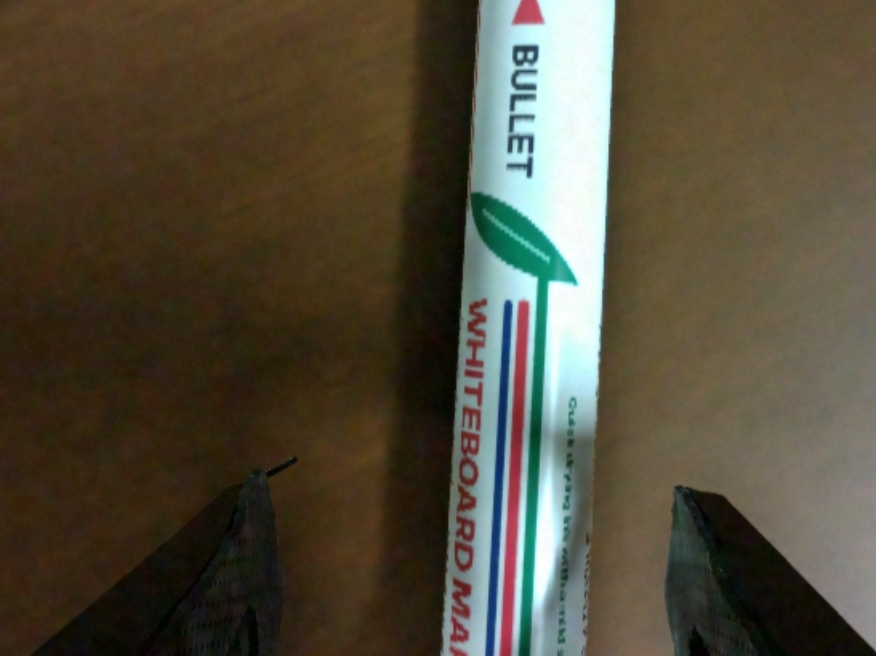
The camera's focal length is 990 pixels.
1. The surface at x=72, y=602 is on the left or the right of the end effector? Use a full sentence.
Relative to my fingers, the surface at x=72, y=602 is on my left.
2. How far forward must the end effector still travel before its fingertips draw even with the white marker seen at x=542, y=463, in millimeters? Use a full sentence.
Counting only the direction the gripper points, the white marker seen at x=542, y=463 is ahead of the jaw tips by 6 millimeters.
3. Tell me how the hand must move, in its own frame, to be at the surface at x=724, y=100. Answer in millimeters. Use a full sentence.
The hand-frame displacement from the fingertips to the surface at x=724, y=100 is 28 millimeters right, 32 millimeters up and 40 millimeters forward.
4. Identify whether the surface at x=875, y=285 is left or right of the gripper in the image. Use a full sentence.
Relative to the end effector, the surface at x=875, y=285 falls on the right.
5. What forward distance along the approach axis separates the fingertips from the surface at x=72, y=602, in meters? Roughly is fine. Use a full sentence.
Depth-wise, along the approach, the surface at x=72, y=602 lies in front of the fingers by 0.01 meters.
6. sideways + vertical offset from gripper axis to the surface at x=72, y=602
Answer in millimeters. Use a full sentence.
In the gripper's own frame, pointing the fingers straight at the surface at x=72, y=602 calls for a shift of 49 millimeters left and 20 millimeters down.
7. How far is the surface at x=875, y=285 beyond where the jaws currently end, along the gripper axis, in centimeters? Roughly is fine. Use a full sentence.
The along-axis distance from the fingertips to the surface at x=875, y=285 works out to 3 centimeters.
